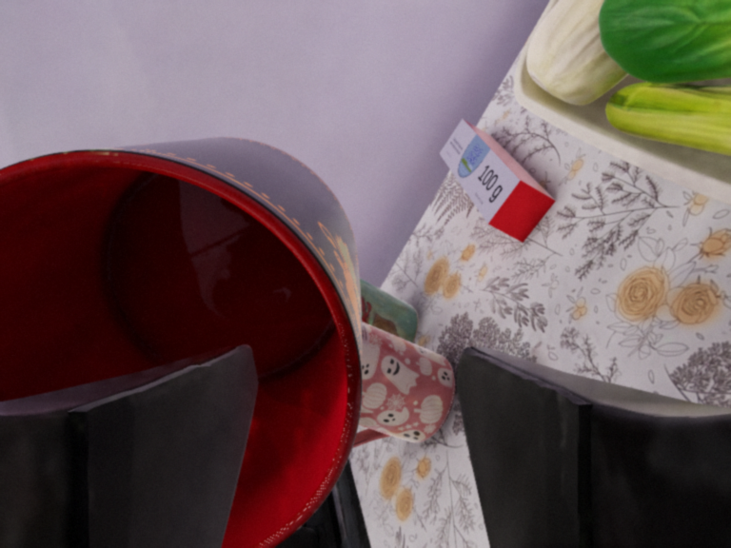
So how far away from us is point (580, 220) in this picture (centimetres)? Leave out the unit.
Answer:
46.5
So how far away from us is point (15, 224) in this picture (centimetres)? Leave out the unit.
Answer:
14.7
So how far away from us is point (723, 52) in this picture (centimetres)? Leave out the unit.
Answer:
31.5
Compared with the jaws, is point (723, 52) on the left or the right?
Answer:
right
